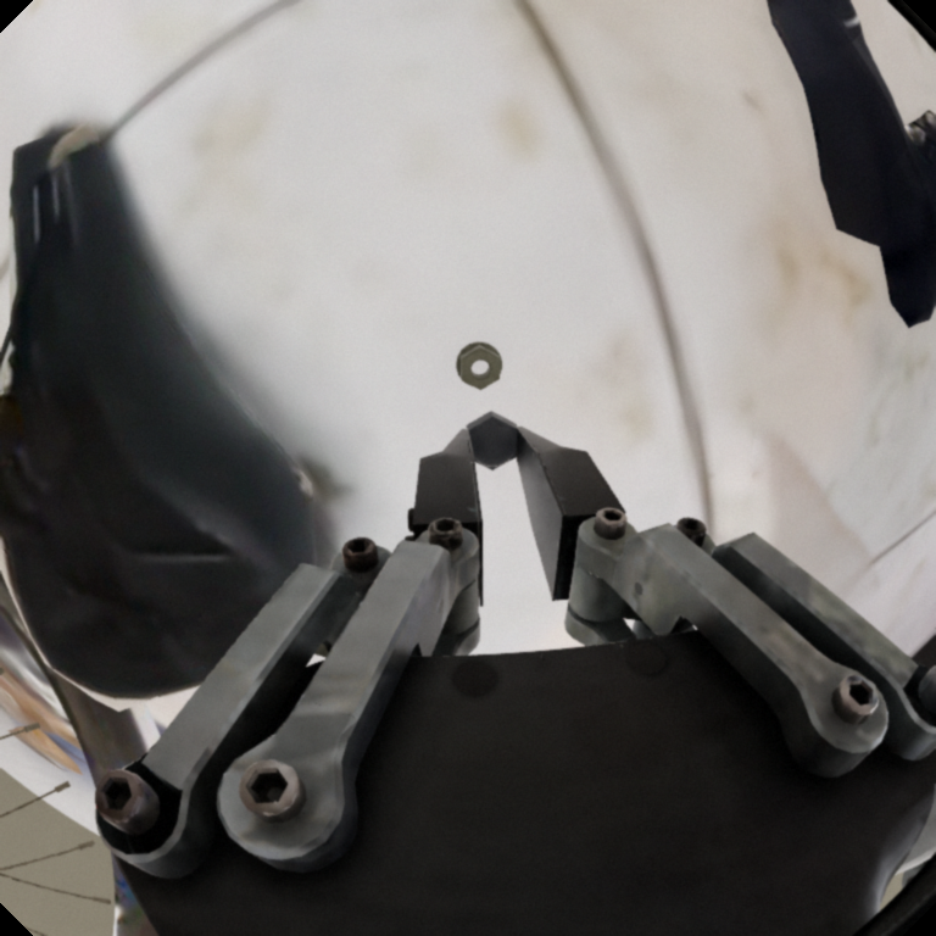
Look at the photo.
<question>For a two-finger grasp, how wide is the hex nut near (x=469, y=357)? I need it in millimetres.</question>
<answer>Best guess: 14 mm.</answer>
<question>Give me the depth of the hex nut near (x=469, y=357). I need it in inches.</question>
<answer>Roughly 6.0 in from the viewpoint.</answer>
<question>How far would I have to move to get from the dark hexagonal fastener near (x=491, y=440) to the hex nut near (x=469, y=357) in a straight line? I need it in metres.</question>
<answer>They're about 0.045 m apart.</answer>
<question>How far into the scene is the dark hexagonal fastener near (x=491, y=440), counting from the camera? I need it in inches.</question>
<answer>Approximately 4.8 in.</answer>
